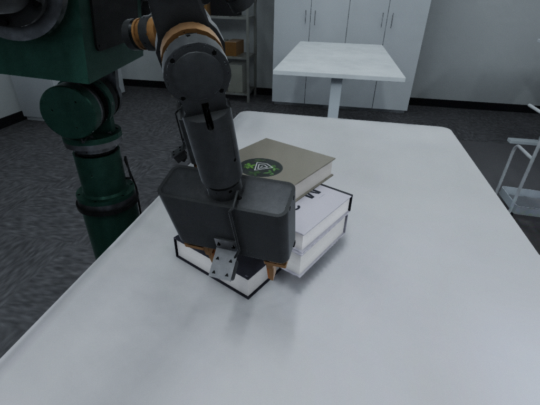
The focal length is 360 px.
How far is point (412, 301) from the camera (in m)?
0.567
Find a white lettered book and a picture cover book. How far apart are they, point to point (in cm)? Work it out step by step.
White lettered book: at (311, 225), depth ≈ 52.6 cm
Picture cover book: at (299, 265), depth ≈ 53.8 cm
Gap in the image plane ≈ 6.4 cm
Depth gap = 53.8 - 52.6 = 1.2 cm
Distance = sqrt(gap in the image plane^2 + depth gap^2) = sqrt(6.4^2 + 1.2^2) = 6.5 cm
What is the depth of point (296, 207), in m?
0.568
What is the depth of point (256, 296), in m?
0.570
